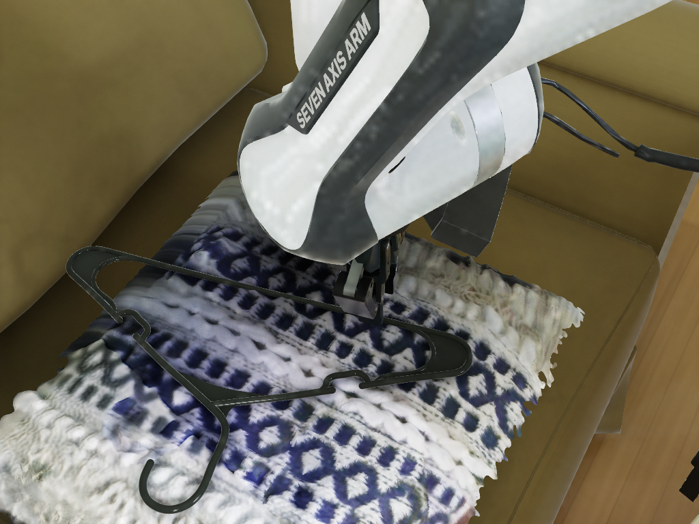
Compute the depth of the dark clothes hanger seen at (78, 265) in camera coordinates. Report lengths in millimeters.
838
Is pixel (646, 471) or pixel (510, 155) the nearer one?
pixel (510, 155)
Need to know the nearer one: pixel (518, 318) or pixel (447, 227).
pixel (447, 227)
Quick one: depth of pixel (117, 254) (millimeters)?
846
Tell me the distance between the camera and pixel (497, 196). Report lengths in millimeters.
590
